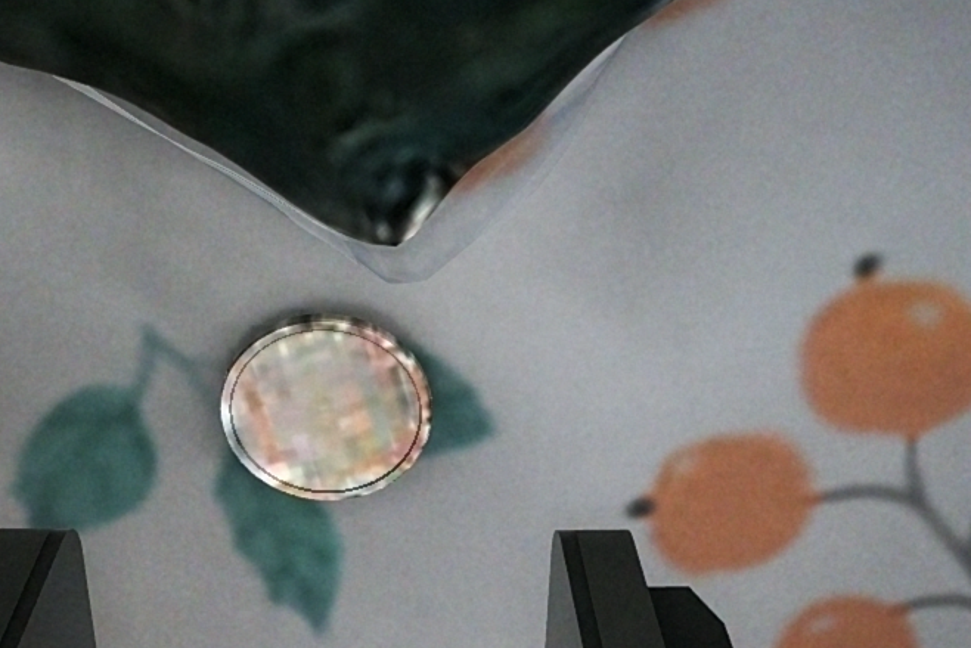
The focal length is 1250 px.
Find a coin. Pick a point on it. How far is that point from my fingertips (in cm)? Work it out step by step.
Where the fingertips would meet: pixel (315, 636), depth ≈ 11.7 cm
Coin: pixel (369, 422), depth ≈ 14.7 cm
Forward = object depth − fingertip depth = 14.7 − 11.7 = 3.0 cm
Right of the fingertips ≈ 0.4 cm
Down from the fingertips ≈ -1.7 cm
Straight-line distance = √(forward² + right² + down²) = √(3.0² + 0.4² + (-1.7)²) = 3.5 cm
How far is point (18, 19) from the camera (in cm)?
11.0
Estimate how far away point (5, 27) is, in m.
0.110
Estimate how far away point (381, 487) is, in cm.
15.1
